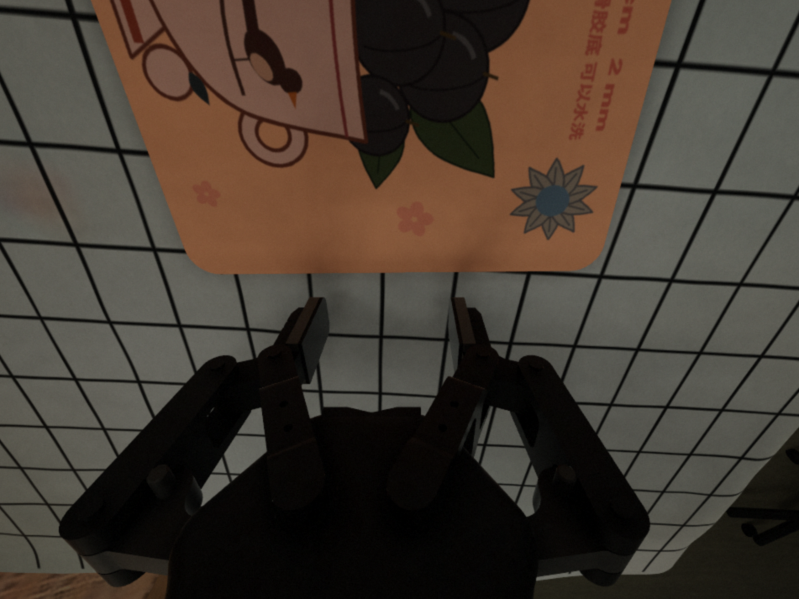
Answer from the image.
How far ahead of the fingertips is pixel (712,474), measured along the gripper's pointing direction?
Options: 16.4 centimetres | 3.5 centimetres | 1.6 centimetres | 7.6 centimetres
1.6 centimetres
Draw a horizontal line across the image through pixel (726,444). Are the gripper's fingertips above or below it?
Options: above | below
above
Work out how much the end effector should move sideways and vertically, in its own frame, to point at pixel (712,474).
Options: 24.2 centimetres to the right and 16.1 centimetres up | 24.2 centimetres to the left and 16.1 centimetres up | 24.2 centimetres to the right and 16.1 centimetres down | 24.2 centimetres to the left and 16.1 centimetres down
24.2 centimetres to the right and 16.1 centimetres down
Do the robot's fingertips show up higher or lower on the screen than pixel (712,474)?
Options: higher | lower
higher
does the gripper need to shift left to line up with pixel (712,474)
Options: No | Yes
No
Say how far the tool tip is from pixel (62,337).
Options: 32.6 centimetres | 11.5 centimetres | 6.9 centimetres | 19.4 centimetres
19.4 centimetres
